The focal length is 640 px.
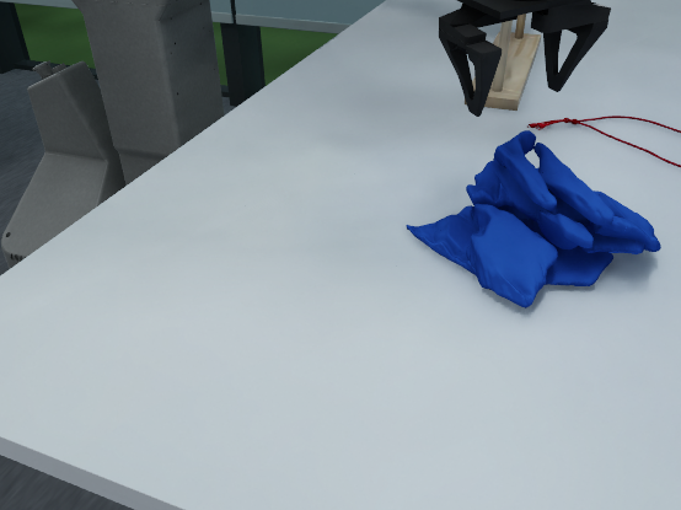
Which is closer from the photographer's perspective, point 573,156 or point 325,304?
point 325,304

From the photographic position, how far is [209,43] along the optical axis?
4.070ft

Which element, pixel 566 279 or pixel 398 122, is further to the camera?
pixel 398 122

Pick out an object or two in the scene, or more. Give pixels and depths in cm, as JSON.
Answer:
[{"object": "blue towel", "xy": [550, 235], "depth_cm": 59.5}]

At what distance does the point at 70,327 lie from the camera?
22.37 inches

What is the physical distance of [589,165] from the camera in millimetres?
786

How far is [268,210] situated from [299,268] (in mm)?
116

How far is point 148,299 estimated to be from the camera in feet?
1.958

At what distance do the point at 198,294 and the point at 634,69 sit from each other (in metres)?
0.854

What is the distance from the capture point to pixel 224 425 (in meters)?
0.477

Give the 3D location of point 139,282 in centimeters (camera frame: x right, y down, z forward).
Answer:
(-19.1, 2.5, 61.8)

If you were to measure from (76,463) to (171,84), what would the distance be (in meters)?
0.836

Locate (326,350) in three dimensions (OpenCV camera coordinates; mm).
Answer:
(-11, 78, 536)

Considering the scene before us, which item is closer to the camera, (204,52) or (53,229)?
(204,52)

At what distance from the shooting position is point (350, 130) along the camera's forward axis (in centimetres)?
88.4

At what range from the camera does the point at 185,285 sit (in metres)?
0.612

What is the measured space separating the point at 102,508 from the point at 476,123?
38.87 inches

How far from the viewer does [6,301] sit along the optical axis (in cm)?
59.9
